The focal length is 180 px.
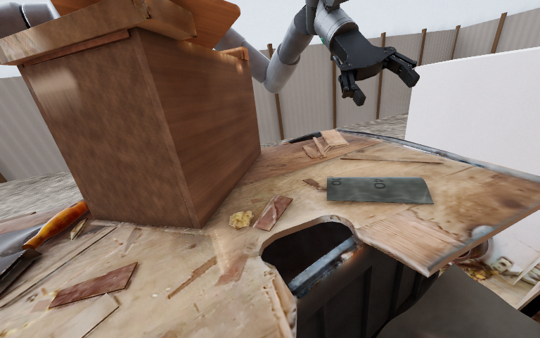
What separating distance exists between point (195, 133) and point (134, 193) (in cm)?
11.4

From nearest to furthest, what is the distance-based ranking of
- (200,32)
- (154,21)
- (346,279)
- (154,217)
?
(154,21)
(346,279)
(200,32)
(154,217)

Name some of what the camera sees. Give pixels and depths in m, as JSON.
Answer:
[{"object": "thin wood strip", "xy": [417, 159], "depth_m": 0.294}, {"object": "small pale wood strip", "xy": [91, 316], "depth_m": 0.154}, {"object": "wooden box", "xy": [176, 132], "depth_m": 0.192}, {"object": "reddish rectangular scrap", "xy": [270, 222], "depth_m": 0.221}]

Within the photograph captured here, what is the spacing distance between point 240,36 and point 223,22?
50.1 centimetres

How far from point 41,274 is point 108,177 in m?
0.119

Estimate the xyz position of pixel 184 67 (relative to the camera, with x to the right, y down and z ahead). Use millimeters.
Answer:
(-94, -111, 203)

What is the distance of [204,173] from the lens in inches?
9.33

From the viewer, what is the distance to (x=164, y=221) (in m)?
0.244

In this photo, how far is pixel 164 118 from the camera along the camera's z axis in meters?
0.180

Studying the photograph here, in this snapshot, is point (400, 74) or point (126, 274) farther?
point (400, 74)

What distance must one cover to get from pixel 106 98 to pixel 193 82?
87 mm

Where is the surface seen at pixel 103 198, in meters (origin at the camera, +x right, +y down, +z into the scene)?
(-0.235, 0.041, 0.259)

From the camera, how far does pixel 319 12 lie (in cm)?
36.0

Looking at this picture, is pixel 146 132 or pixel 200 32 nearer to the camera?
pixel 146 132

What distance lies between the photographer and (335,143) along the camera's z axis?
1.404 feet

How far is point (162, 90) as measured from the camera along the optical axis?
0.576 feet

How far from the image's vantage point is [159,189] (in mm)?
222

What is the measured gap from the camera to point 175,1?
6.62 inches
